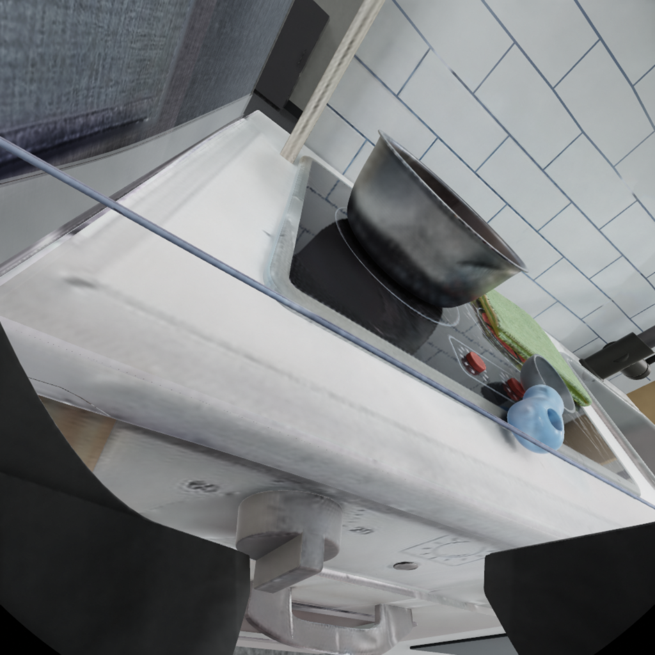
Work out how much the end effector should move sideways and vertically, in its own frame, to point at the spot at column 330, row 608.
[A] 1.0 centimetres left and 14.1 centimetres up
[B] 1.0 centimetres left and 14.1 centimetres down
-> B
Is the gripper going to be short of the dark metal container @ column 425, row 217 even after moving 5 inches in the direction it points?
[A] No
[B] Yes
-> A
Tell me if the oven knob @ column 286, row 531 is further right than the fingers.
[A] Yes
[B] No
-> B
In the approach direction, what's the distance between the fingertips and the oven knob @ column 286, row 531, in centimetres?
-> 1.6 centimetres
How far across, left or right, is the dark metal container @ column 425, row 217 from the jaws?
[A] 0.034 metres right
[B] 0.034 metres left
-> A
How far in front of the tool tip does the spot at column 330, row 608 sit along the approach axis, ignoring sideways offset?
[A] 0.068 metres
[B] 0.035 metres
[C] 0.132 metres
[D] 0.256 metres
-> C
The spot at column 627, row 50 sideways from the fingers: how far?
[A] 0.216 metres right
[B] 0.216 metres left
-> A
